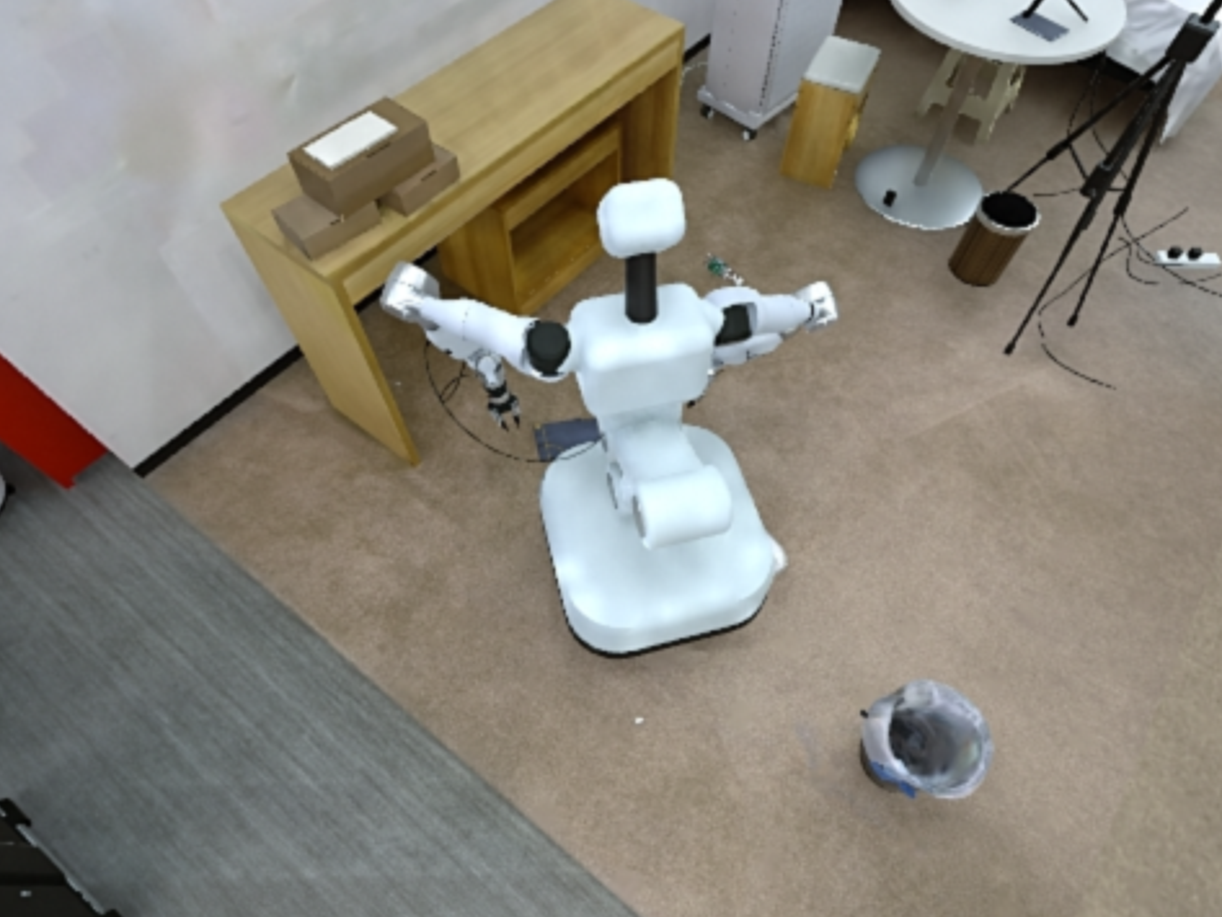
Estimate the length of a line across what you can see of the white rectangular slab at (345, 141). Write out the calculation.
True span ≈ 18.4 cm
Edge pixels: (315, 159), (384, 120)
Apparent span = √((384 − 315)² + (159 − 120)²) = 79 px
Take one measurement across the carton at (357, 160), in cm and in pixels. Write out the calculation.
True span ≈ 32.2 cm
Edge pixels: (302, 193), (425, 122)
Apparent span = √((425 − 302)² + (193 − 122)²) = 142 px
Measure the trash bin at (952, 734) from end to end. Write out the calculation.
True span ≈ 25.9 cm
Edge pixels: (927, 680), (927, 793)
Apparent span = 793 − 680 = 113 px
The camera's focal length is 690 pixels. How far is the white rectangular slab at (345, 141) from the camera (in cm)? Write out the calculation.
Distance = focal length × true span ÷ apparent span = 690 × 18.4 ÷ 79 = 160.7 cm
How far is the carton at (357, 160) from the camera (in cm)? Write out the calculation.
Distance = focal length × true span ÷ apparent span = 690 × 32.2 ÷ 142 = 156.5 cm
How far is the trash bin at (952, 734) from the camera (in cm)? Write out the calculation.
Distance = focal length × true span ÷ apparent span = 690 × 25.9 ÷ 113 = 158.2 cm
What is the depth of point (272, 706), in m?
1.876
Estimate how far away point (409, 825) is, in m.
1.748
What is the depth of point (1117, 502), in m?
2.248
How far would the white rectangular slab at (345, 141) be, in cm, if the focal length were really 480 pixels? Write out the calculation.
Distance = focal length × true span ÷ apparent span = 480 × 18.4 ÷ 79 = 111.8 cm
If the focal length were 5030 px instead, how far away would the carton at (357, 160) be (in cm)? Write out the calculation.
Distance = focal length × true span ÷ apparent span = 5030 × 32.2 ÷ 142 = 1140.6 cm
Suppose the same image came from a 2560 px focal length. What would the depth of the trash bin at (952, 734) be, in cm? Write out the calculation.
Distance = focal length × true span ÷ apparent span = 2560 × 25.9 ÷ 113 = 586.8 cm
